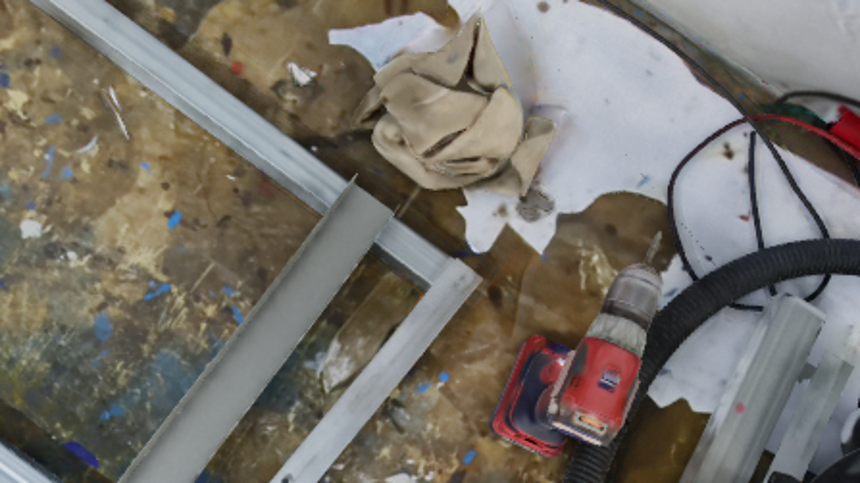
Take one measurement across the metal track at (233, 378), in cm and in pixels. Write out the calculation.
Physical span ≈ 5.8 cm
Endpoints: (211, 361), (258, 396)
Span in the image = √((258 - 211)² + (396 - 361)²) = 59 px
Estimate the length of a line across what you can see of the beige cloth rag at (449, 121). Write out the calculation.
Physical span ≈ 18.0 cm
Endpoints: (406, 54), (497, 194)
Span in the image = √((497 - 406)² + (194 - 54)²) = 167 px
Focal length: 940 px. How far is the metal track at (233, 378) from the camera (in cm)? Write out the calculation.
Depth = focal length × physical span / span in the image = 940 × 5.8 / 59 = 92.4 cm
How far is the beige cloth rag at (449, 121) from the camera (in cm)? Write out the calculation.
Depth = focal length × physical span / span in the image = 940 × 18.0 / 167 = 101.3 cm
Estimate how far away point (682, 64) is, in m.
1.08
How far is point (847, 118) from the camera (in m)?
1.04
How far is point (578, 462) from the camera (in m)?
0.95
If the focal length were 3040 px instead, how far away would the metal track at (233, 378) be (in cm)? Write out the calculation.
Depth = focal length × physical span / span in the image = 3040 × 5.8 / 59 = 298.8 cm
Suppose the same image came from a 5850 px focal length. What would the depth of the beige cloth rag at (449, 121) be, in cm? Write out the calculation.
Depth = focal length × physical span / span in the image = 5850 × 18.0 / 167 = 630.5 cm
